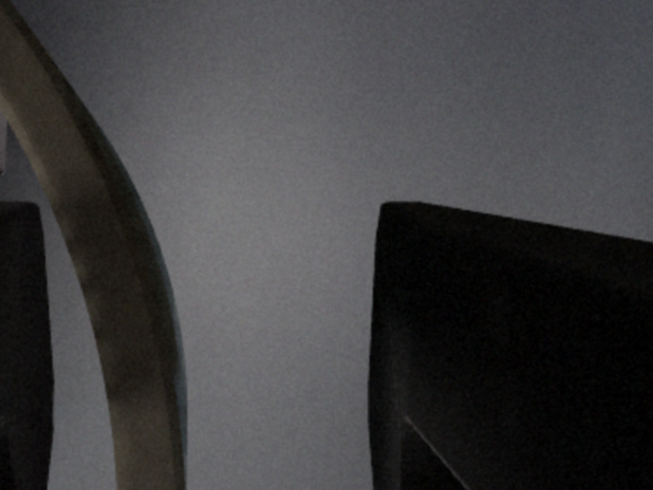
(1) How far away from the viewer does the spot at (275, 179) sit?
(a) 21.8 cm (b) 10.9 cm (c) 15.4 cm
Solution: c
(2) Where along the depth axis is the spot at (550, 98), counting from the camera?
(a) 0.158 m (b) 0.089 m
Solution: a
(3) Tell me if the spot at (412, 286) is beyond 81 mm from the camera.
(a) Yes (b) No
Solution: b
